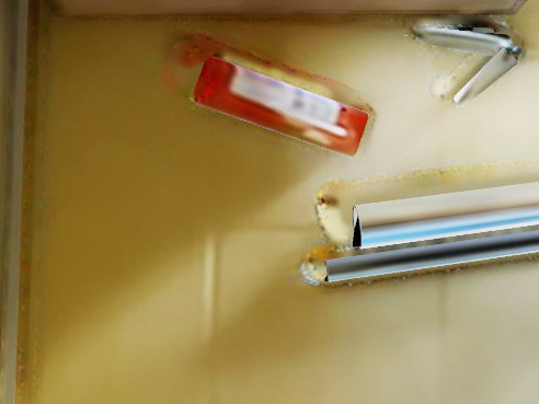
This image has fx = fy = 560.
will need to grip the small red box at (257, 99), how wide is it
=> 2.2 centimetres
How big is the small red box at (257, 99) along its longest side?
=> 7.8 centimetres
